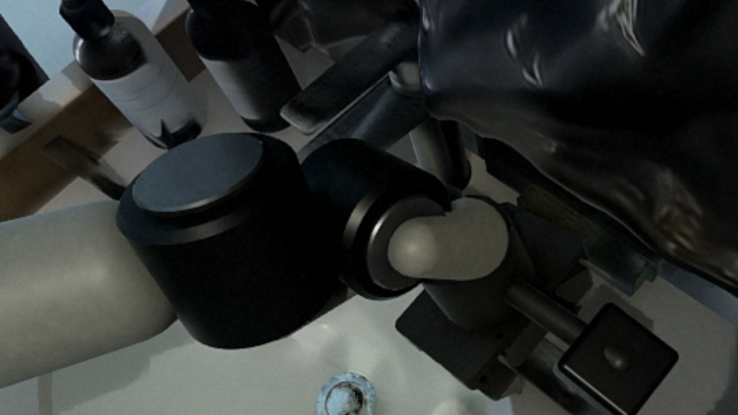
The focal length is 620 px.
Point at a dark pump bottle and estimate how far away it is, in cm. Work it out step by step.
Position in the image: (127, 78)
Edge pixels: (113, 102), (171, 59)
Span in pixels = √((171 - 113)² + (102 - 59)²) = 72 px
True span ≈ 5.9 cm
Distance = focal length · true span / span in pixels = 620 · 5.9 / 72 = 50.8 cm
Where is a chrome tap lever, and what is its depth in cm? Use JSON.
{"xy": [319, 97], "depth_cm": 35.5}
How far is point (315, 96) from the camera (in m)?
0.36
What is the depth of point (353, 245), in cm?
23.8
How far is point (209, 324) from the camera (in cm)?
21.9
